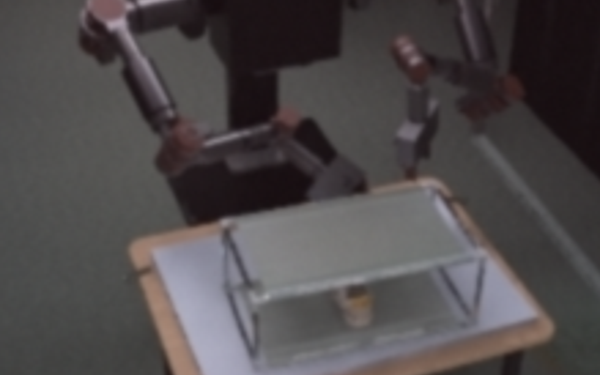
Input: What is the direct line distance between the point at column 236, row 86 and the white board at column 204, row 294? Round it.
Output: Approximately 0.8 metres
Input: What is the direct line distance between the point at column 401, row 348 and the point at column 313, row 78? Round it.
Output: Approximately 2.2 metres
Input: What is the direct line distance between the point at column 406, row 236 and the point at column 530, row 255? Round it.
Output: Approximately 1.3 metres
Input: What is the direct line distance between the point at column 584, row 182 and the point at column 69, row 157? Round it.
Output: Approximately 1.8 metres
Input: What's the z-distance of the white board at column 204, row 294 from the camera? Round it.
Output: Approximately 2.3 metres
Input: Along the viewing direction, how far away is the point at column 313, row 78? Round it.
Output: Approximately 4.2 metres
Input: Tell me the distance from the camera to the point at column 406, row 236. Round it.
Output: Approximately 2.2 metres
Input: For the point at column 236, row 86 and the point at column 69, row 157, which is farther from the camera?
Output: The point at column 69, row 157
